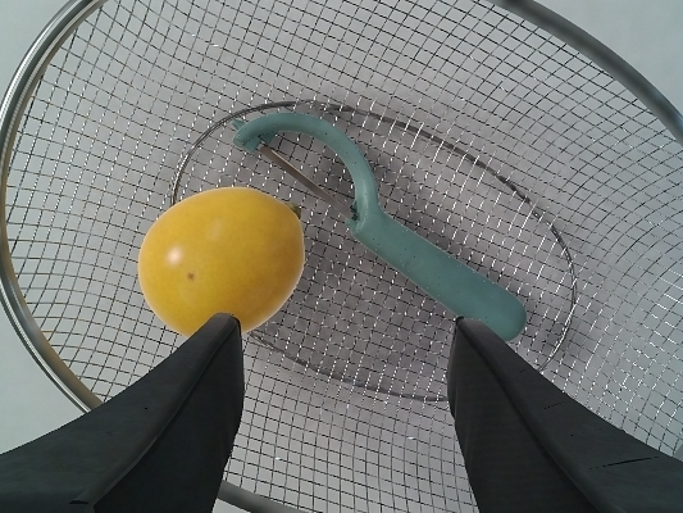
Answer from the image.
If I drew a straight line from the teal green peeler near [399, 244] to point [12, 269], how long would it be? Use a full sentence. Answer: Measured in 3D, the distance from the teal green peeler near [399, 244] to point [12, 269] is 14.8 centimetres.
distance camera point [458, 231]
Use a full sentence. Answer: The image puts point [458, 231] at a depth of 26.8 centimetres.
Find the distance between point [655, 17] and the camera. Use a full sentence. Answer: Seen from the camera, point [655, 17] lies at a depth of 26.9 centimetres.
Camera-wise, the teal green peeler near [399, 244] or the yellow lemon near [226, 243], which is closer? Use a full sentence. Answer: Of the teal green peeler near [399, 244] and the yellow lemon near [226, 243], the shallower in depth is the yellow lemon.
